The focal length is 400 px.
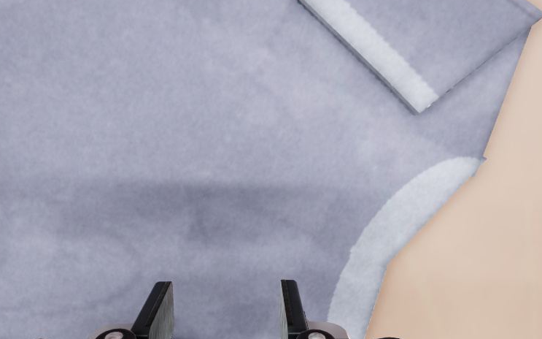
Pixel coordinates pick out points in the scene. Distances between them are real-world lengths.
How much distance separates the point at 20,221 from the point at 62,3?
0.404 ft

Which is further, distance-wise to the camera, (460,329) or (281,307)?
(460,329)

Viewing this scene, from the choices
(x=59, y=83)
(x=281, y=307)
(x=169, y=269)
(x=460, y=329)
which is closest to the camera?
(x=281, y=307)

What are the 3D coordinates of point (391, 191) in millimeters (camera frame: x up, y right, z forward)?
(-13, 69, 236)

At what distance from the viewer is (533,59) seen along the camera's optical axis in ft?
0.761

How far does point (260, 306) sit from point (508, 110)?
18.4cm

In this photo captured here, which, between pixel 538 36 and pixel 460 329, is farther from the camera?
pixel 460 329

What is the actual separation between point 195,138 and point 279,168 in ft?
0.164

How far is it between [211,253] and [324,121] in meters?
0.101

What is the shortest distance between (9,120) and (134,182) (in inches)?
2.94

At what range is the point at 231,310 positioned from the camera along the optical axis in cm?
24.4

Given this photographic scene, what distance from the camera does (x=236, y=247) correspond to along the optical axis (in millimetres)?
237

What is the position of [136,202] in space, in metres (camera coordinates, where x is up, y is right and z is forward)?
(-0.019, -0.078, 0.230)

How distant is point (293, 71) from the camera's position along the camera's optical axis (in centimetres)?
22.2

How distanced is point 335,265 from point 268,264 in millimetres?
41

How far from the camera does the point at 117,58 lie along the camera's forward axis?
21.7cm

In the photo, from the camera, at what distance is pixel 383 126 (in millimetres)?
229

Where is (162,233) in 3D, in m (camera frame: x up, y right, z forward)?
(-0.038, -0.064, 0.234)

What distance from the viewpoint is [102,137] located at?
0.223 metres

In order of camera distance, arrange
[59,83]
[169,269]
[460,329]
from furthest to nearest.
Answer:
[460,329]
[169,269]
[59,83]

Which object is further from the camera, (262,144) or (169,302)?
(262,144)

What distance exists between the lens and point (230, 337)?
0.810 feet

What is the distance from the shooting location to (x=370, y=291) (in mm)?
246
